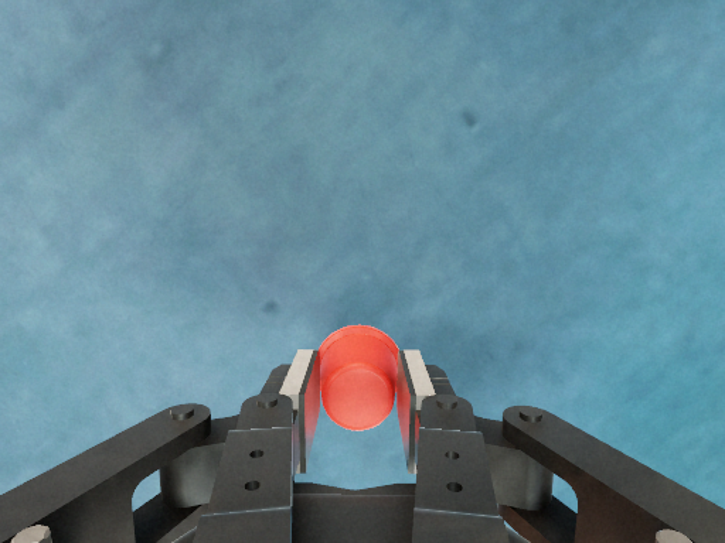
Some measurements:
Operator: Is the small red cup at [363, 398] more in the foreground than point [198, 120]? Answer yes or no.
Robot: Yes
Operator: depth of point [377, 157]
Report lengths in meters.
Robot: 0.203 meters
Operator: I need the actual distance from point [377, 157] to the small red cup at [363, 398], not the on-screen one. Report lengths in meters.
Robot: 0.105 meters
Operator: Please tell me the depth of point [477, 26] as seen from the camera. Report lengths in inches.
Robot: 7.7 inches
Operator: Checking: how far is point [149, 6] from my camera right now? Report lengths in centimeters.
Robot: 19.5 centimeters
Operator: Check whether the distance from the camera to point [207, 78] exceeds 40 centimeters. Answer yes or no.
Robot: No
